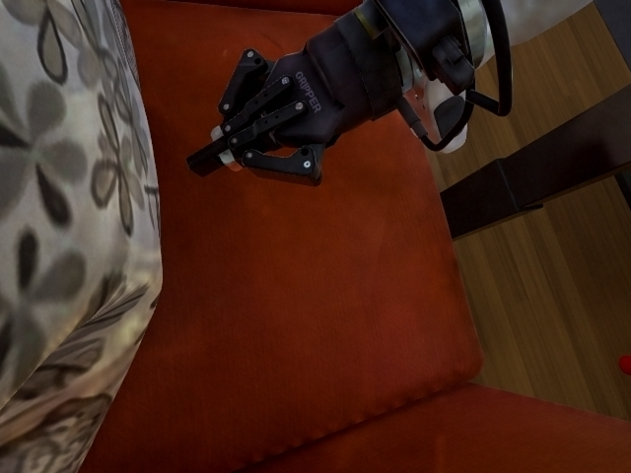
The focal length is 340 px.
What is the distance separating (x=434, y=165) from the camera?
1.144 metres

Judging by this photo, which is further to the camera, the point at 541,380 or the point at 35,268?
the point at 541,380

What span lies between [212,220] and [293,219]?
8.8 cm

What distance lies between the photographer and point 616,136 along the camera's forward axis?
13.95 inches

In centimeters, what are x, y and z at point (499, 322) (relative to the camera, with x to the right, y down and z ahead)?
(56.2, 26.5, 105.3)

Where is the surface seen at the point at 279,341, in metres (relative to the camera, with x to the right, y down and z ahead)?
(-0.037, 0.106, 0.339)

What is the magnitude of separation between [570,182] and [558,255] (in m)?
1.006

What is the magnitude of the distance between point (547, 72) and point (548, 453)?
1.778 m

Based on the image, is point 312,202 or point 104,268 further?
point 312,202

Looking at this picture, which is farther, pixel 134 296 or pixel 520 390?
pixel 520 390

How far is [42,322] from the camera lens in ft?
0.310

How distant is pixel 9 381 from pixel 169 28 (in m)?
0.438

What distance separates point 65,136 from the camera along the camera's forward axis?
4.21 inches

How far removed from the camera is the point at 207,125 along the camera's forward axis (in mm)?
375

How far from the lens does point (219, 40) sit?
0.418 meters

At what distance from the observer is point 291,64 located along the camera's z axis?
0.263 meters

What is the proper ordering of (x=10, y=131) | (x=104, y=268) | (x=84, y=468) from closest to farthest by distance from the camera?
(x=10, y=131) < (x=104, y=268) < (x=84, y=468)

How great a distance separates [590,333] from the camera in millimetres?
1170

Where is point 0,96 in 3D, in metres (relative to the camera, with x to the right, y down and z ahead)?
(-0.080, -0.036, 0.083)

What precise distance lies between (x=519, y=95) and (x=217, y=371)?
63.01 inches

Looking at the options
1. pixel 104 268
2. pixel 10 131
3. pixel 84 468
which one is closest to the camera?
pixel 10 131

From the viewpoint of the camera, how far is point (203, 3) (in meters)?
0.444

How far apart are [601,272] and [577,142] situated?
47.01 inches
